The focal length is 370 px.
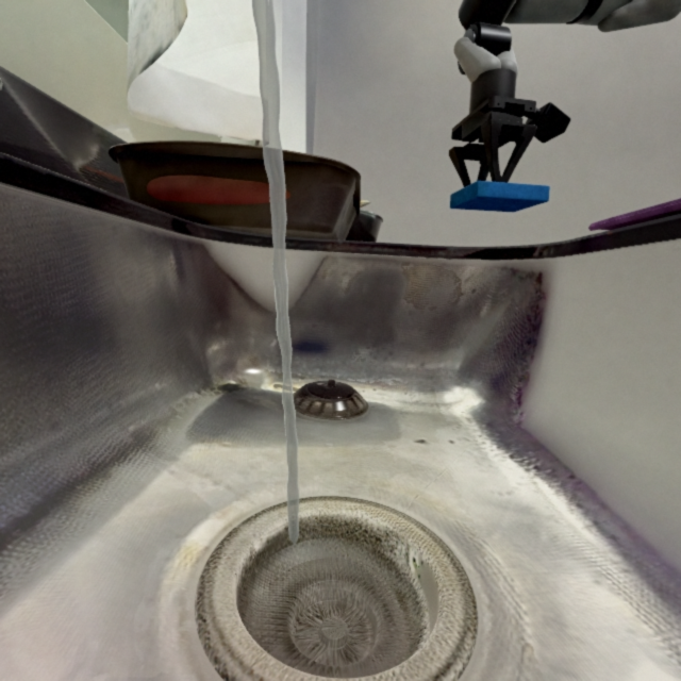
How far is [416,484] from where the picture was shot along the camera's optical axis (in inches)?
9.66

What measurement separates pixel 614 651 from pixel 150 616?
0.172 meters

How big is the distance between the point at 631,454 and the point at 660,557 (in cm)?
6.1

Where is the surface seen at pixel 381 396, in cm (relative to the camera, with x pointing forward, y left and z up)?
(41.4, -4.6, -6.3)

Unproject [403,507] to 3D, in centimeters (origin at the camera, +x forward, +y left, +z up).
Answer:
(22.4, -3.9, -10.2)

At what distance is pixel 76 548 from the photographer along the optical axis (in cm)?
16.5

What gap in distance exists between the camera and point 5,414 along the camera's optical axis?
0.180m

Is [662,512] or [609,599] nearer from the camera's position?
[609,599]

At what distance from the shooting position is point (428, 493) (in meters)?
0.236

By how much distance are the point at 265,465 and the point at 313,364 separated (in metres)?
0.193

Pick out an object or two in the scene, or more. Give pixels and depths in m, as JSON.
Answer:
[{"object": "black sink strainer plug", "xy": [346, 407], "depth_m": 0.348}, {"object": "blue sponge", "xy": [469, 200], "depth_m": 0.493}]

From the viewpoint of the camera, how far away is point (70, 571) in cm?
15.3

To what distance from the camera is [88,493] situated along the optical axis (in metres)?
0.200

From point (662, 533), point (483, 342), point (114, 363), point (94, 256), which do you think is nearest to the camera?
point (662, 533)

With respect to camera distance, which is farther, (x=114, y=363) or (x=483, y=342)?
(x=483, y=342)

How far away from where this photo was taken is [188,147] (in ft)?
1.068

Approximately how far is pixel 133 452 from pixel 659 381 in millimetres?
321

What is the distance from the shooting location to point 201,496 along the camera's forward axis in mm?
215
